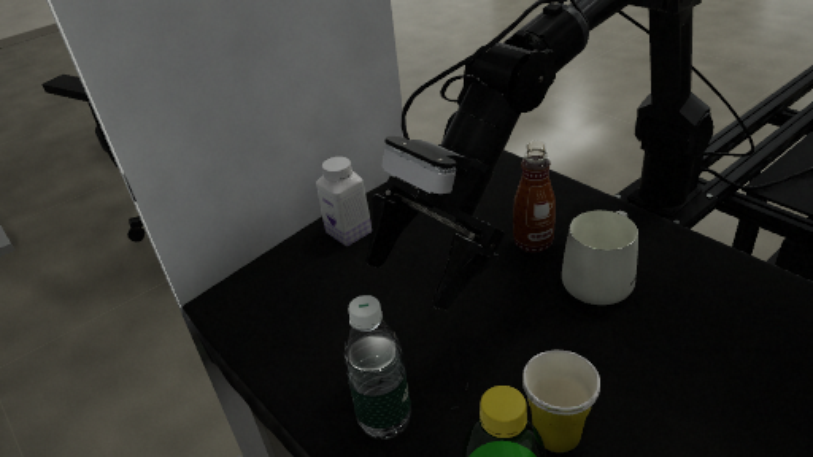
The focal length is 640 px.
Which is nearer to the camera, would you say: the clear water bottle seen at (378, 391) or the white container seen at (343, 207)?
the clear water bottle
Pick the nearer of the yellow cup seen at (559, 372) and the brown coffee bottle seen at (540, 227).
the yellow cup
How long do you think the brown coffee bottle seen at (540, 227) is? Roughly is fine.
16cm
